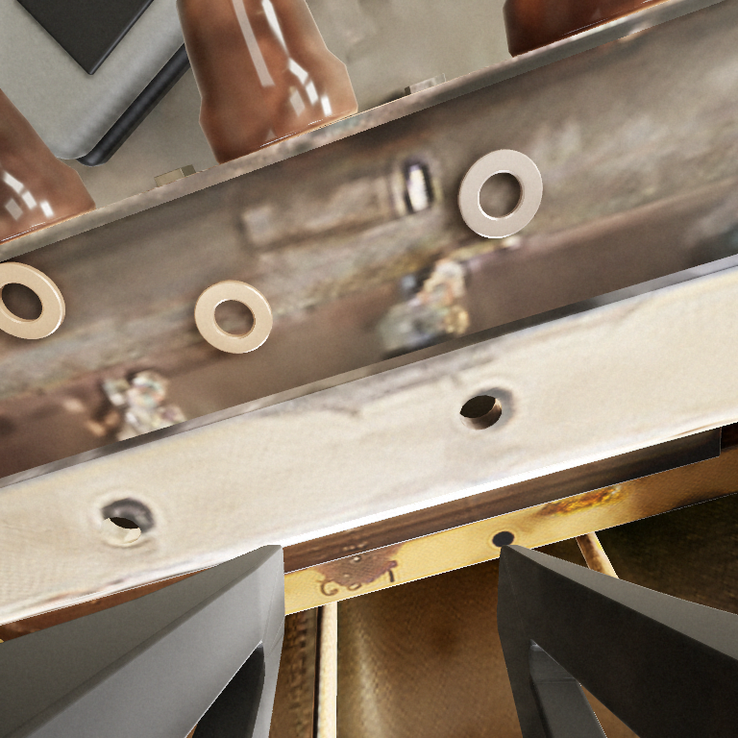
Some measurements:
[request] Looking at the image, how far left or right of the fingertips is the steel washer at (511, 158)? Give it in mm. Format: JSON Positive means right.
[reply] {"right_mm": 34}
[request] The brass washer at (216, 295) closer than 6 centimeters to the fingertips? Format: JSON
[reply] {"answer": false}
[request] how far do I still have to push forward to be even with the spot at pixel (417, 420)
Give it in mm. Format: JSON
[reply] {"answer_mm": 36}
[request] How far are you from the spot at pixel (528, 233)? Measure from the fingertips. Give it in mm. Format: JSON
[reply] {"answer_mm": 107}
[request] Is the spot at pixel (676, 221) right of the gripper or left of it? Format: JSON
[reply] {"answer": "right"}
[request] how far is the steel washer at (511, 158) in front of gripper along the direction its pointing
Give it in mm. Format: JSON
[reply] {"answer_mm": 66}
